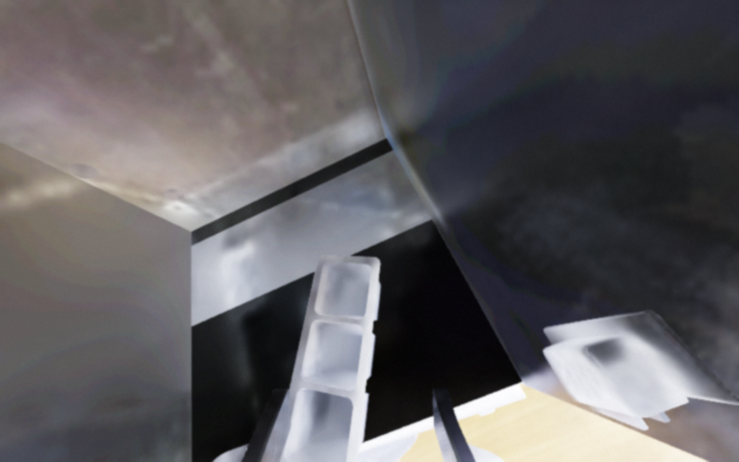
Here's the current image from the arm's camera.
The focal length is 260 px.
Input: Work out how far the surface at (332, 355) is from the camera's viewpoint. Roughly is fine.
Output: 21 cm
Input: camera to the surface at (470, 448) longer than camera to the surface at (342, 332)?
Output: No
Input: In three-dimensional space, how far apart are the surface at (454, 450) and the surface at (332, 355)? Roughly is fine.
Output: 14 cm
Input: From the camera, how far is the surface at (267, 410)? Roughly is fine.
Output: 11 cm
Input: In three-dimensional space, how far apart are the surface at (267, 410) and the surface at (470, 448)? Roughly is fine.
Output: 8 cm
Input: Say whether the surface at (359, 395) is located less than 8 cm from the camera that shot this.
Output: No
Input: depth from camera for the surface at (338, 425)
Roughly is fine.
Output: 20 cm
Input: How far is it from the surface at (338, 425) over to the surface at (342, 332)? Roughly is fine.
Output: 7 cm
